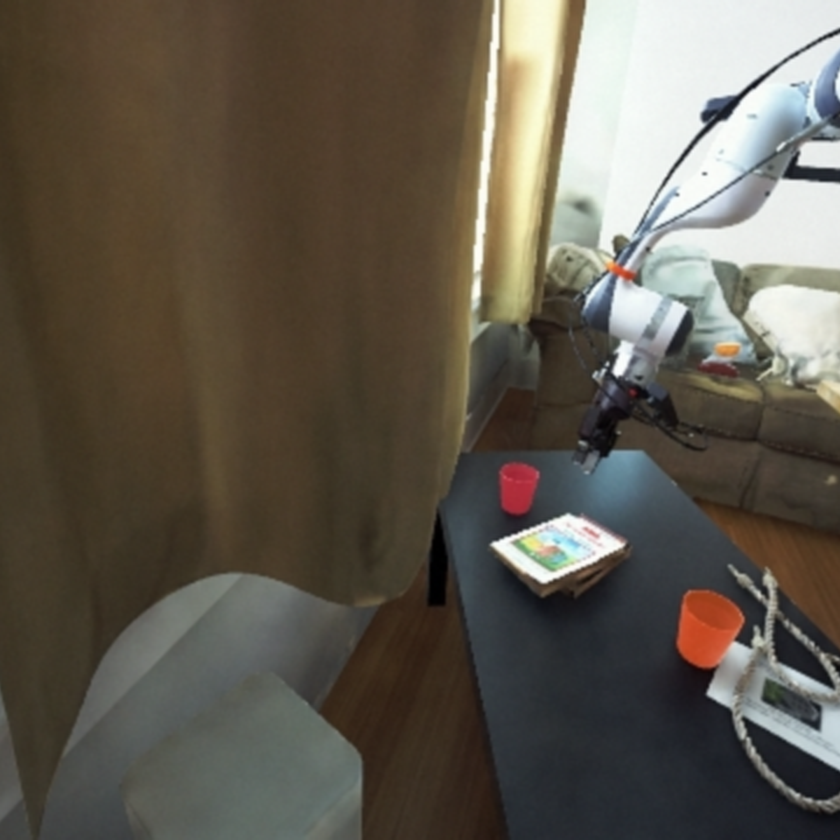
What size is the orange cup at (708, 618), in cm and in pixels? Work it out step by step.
Real size: about 10.3 cm
Opposite edges: (688, 660), (720, 595)
Size in pixels = sqrt((720 - 688)^2 + (660 - 595)^2) = 72 px
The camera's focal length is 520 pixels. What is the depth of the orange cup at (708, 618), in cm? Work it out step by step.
Distance from the camera = focal length * real size / size in pixels = 520 * 10.3 / 72 = 74.4 cm
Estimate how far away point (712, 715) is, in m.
0.661
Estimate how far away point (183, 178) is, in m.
0.354
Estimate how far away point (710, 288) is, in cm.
207.7
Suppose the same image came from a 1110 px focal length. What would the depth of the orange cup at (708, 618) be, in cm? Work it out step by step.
Distance from the camera = focal length * real size / size in pixels = 1110 * 10.3 / 72 = 158.8 cm
